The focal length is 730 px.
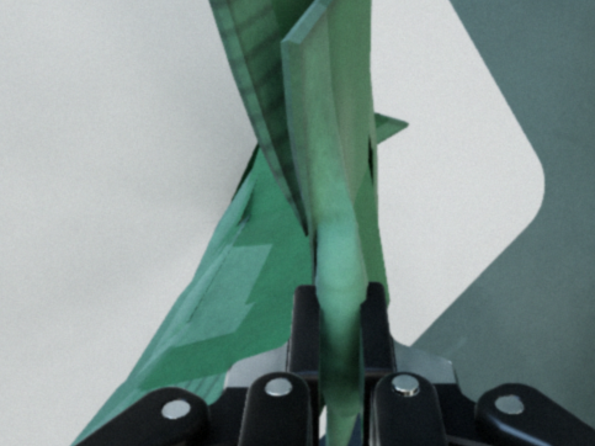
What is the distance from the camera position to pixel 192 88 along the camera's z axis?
1.666 ft

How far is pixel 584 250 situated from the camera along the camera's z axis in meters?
1.685

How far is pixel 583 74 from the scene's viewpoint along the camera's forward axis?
5.335 feet

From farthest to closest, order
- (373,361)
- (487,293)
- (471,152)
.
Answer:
(487,293)
(471,152)
(373,361)

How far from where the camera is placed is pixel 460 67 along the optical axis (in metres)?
0.596

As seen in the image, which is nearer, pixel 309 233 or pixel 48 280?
pixel 309 233

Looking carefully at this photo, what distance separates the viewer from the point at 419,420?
12.9cm

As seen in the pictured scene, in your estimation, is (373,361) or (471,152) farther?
(471,152)

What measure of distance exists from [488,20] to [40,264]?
1.254 m

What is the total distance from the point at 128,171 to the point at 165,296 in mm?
91

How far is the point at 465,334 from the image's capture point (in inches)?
61.72

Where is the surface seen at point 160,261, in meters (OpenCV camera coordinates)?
(-0.095, 0.027, 0.512)

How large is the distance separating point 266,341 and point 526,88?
1.427 metres

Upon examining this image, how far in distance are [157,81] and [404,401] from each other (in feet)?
1.320

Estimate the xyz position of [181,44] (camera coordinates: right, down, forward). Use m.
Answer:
(-0.079, -0.122, 0.501)

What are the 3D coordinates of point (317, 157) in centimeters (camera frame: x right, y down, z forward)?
(0.4, -1.5, 16.4)

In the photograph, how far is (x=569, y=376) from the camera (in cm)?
170.9

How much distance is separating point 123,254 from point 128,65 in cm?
12.6

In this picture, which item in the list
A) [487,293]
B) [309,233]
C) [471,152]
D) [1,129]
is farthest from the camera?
[487,293]

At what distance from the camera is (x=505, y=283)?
1599 mm

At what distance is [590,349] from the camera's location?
68.01 inches

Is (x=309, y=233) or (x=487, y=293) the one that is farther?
(x=487, y=293)

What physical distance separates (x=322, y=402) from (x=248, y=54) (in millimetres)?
102
